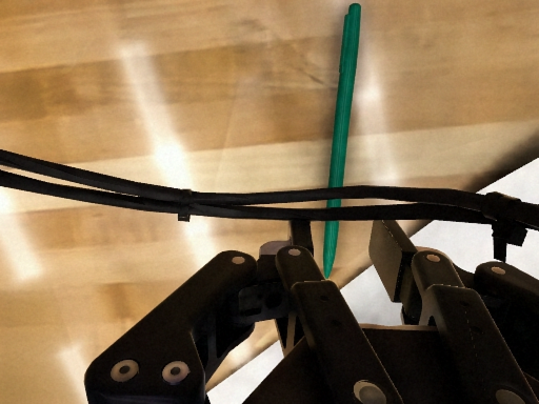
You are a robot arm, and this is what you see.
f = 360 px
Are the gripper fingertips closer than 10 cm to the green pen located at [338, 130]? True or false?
true
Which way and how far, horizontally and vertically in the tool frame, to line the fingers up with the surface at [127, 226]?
11.6 cm to the left, 2.4 cm down
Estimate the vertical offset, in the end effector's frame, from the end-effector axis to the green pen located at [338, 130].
3.5 cm up
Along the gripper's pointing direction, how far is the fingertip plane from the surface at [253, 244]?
4.4 cm
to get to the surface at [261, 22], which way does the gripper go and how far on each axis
3.5 cm to the left, 8.7 cm up, 5.9 cm forward
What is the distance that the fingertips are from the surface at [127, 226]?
12.8 cm
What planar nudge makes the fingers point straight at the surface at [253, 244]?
4.1 cm to the left, 3.4 cm down
